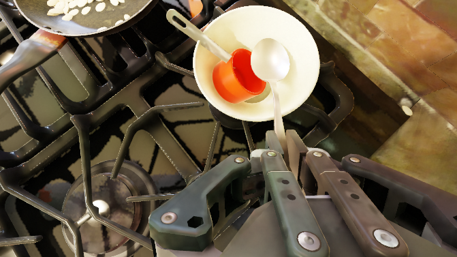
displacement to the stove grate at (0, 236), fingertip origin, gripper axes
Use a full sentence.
Relative to the gripper's fingertips, the stove grate at (0, 236) is positioned 0.305 meters left, 0.141 meters down and 0.033 meters forward.
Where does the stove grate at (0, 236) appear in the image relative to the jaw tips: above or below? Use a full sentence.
The stove grate at (0, 236) appears below the jaw tips in the image.
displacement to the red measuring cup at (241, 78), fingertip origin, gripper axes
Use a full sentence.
Relative to the gripper's fingertips, the red measuring cup at (241, 78) is positioned 0.028 meters left, 0.031 meters up and 0.106 meters forward.
